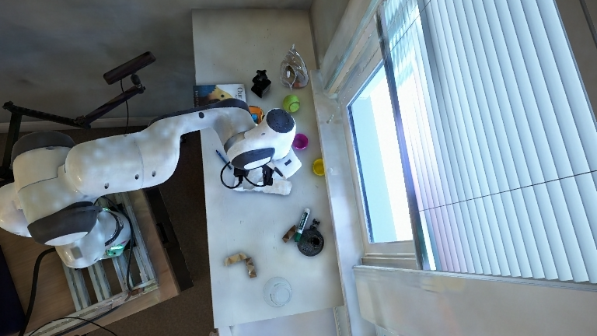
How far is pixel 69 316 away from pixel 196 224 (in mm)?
1018

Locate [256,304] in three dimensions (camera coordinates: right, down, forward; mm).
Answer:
(-136, 439, 1100)

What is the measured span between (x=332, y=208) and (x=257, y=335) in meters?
0.565

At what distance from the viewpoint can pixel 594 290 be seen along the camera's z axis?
1.226 ft

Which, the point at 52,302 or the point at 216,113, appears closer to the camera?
the point at 216,113

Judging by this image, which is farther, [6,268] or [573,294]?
[6,268]

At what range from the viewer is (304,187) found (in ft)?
4.019

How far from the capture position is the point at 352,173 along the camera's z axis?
1.179 m

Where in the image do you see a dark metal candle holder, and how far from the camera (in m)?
(311, 247), 1.157 m

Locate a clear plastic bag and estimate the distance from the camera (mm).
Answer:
(290, 58), 1236 mm

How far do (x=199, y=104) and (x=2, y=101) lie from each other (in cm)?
129.6

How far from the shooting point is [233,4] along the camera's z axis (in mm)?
1323

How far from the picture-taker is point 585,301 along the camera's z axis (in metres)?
0.381

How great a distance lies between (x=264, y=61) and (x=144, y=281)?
0.924 meters

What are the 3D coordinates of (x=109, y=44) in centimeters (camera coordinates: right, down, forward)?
(-79.9, -52.2, 145.0)

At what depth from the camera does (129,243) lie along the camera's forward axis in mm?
1239

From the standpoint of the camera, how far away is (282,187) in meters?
1.161

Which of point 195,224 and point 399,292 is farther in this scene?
point 195,224

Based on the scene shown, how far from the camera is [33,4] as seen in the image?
3.906ft
